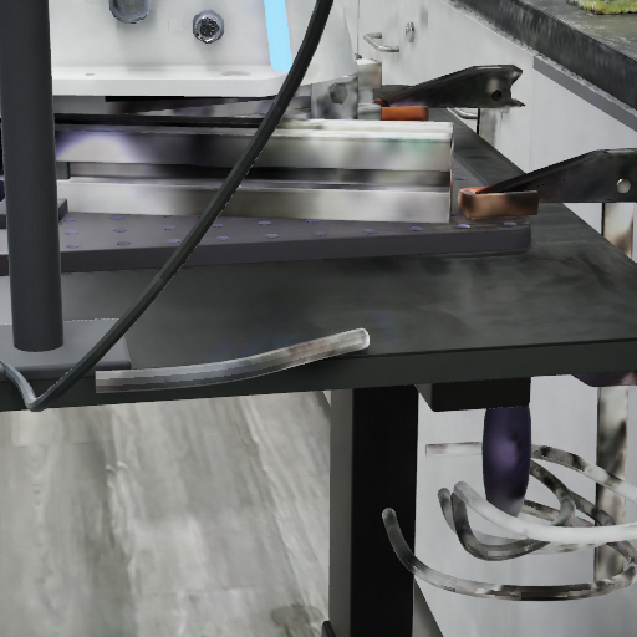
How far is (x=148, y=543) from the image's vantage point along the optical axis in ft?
8.02

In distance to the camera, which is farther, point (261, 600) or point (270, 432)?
point (270, 432)

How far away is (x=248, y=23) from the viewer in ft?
2.97

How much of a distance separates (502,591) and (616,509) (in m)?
0.11

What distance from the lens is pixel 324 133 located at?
893 mm

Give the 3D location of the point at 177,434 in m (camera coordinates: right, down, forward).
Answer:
(-0.236, 0.194, 2.827)

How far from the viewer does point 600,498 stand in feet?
3.18

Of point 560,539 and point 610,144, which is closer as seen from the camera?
point 560,539

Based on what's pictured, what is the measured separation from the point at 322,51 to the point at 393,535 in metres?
0.27

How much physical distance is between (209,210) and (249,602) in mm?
1798

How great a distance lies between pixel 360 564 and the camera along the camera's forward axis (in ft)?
3.47

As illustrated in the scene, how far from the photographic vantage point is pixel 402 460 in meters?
1.04

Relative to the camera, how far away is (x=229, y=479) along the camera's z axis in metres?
2.66

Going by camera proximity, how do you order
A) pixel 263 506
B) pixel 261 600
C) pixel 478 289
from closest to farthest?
pixel 478 289, pixel 261 600, pixel 263 506

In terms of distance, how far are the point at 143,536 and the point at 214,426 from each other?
43.0 cm

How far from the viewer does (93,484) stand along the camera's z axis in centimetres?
263.6

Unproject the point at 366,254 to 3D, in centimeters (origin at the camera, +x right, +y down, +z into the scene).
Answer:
(2.5, -3.3, 87.7)

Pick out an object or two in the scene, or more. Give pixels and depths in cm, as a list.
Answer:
- grey curved tube (189, 376): 69.4 cm
